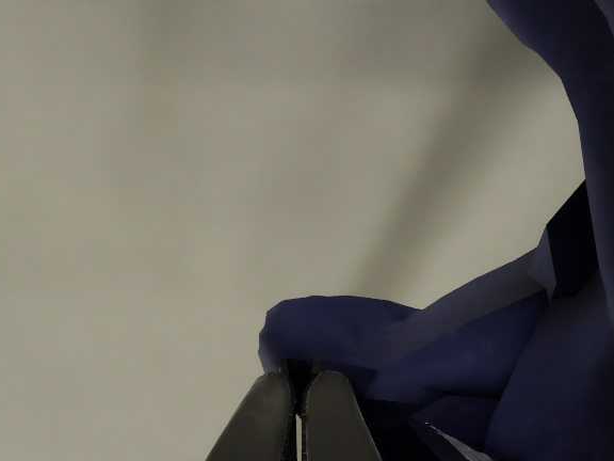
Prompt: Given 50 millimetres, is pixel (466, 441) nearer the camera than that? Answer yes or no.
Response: No.

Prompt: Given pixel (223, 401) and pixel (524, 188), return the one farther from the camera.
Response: Pixel (223, 401).

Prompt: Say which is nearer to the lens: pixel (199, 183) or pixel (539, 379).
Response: Pixel (539, 379).

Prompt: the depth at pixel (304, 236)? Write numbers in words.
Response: Two hundred nine millimetres.

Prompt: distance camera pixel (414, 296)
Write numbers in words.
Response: Two hundred nineteen millimetres.

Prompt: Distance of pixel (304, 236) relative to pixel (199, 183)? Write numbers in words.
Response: Thirty-four millimetres.

